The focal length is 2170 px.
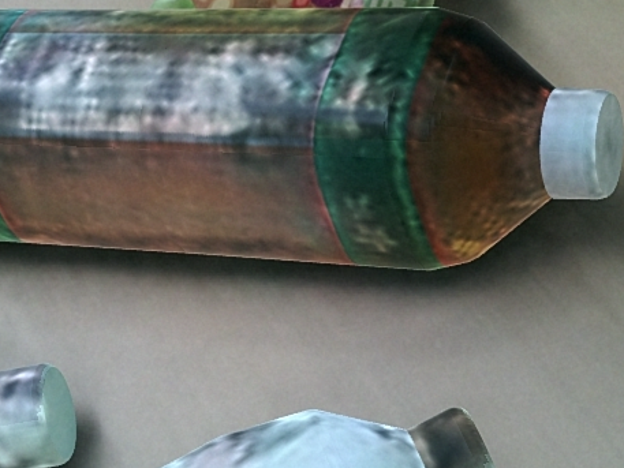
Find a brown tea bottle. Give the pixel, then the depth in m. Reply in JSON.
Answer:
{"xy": [12, 123], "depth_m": 0.620}

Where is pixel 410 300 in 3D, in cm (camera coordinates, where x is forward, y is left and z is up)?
(61.2, -2.8, -1.9)

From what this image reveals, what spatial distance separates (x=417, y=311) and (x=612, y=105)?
7.9 cm

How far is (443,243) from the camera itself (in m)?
0.591

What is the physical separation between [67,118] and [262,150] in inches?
2.44

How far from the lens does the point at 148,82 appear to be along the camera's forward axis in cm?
60.8

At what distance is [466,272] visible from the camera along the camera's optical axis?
61.3cm

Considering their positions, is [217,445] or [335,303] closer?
[217,445]

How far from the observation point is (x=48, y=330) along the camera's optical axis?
0.643 metres

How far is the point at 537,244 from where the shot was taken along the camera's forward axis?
61.3 cm

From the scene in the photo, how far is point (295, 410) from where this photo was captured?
1.953 ft

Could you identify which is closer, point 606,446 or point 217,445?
point 217,445

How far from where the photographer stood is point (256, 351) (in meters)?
0.614

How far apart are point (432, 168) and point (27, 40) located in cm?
13.8

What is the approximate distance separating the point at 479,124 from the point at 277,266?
0.090 m

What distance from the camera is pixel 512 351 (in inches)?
23.18

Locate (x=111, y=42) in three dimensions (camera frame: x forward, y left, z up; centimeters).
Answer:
(62.5, 5.8, 5.5)

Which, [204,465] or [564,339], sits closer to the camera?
[204,465]
